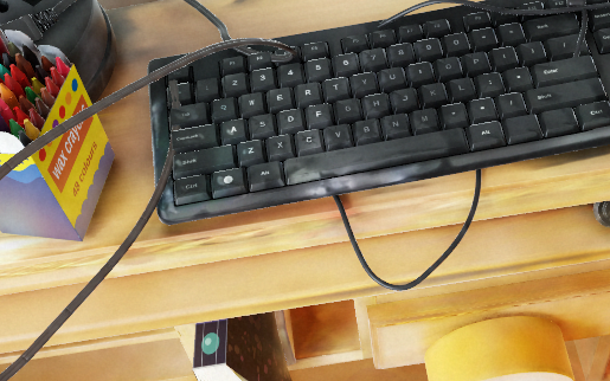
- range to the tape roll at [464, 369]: 745 millimeters
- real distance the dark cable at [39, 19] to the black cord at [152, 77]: 119 millimeters
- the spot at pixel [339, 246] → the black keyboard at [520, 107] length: 147 millimeters
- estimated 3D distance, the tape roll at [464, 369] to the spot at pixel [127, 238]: 308 millimeters
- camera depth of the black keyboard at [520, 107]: 599 millimeters
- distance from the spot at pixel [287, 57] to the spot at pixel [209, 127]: 72 millimeters
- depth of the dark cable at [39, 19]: 620 millimeters
